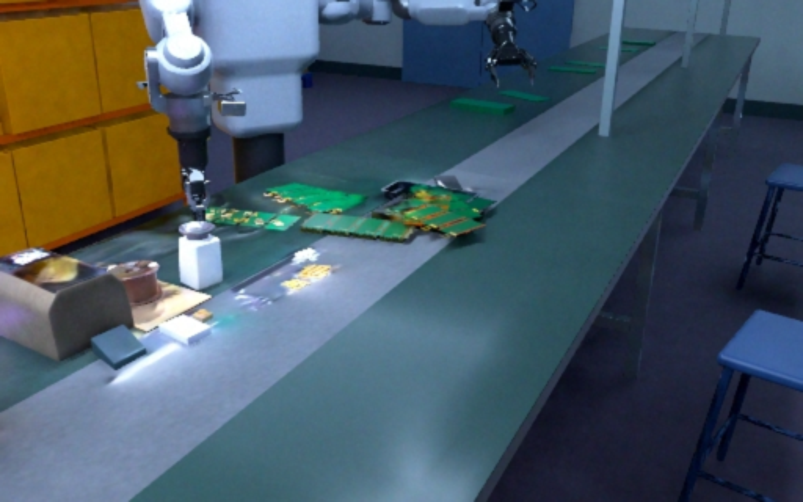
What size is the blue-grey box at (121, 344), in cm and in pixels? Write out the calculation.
True size ≈ 5.3 cm
Opposite edges: (97, 357), (136, 338)
Size in the image = √((136 - 97)² + (357 - 338)²) = 43 px
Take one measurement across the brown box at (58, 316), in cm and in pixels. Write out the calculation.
True size ≈ 13.1 cm
Opposite edges: (46, 355), (77, 260)
Size in the image = √((77 - 46)² + (355 - 260)²) = 100 px
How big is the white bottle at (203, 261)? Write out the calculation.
True size ≈ 6.4 cm
Opposite edges: (179, 263), (220, 260)
Size in the image = √((220 - 179)² + (263 - 260)²) = 41 px
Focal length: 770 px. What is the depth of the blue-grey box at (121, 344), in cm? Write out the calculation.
Distance = focal length × true size / size in the image = 770 × 5.3 / 43 = 94.9 cm
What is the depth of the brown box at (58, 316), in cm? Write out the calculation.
Distance = focal length × true size / size in the image = 770 × 13.1 / 100 = 100.9 cm
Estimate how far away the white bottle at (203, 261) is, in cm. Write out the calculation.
Distance = focal length × true size / size in the image = 770 × 6.4 / 41 = 120.2 cm
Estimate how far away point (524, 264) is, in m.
1.305
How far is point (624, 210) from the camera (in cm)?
157.4
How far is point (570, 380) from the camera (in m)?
2.371
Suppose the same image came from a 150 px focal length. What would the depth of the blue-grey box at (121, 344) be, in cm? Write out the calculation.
Distance = focal length × true size / size in the image = 150 × 5.3 / 43 = 18.5 cm
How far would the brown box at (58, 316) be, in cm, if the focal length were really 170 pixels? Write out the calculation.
Distance = focal length × true size / size in the image = 170 × 13.1 / 100 = 22.3 cm
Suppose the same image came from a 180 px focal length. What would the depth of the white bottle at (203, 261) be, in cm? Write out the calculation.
Distance = focal length × true size / size in the image = 180 × 6.4 / 41 = 28.1 cm
